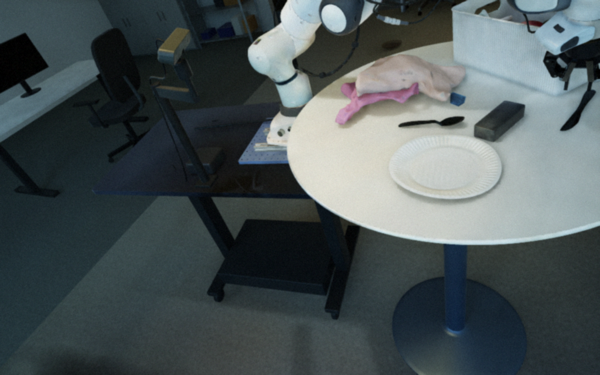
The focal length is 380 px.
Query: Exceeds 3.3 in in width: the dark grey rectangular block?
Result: no
